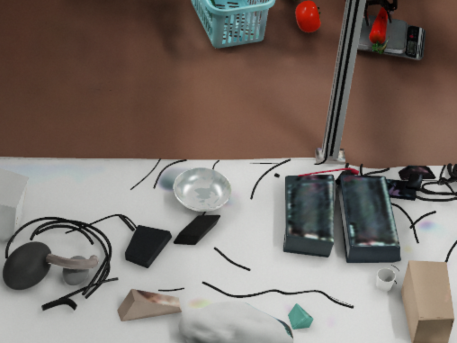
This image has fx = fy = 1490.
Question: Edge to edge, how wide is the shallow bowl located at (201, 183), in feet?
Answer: I'd say 0.5 ft.

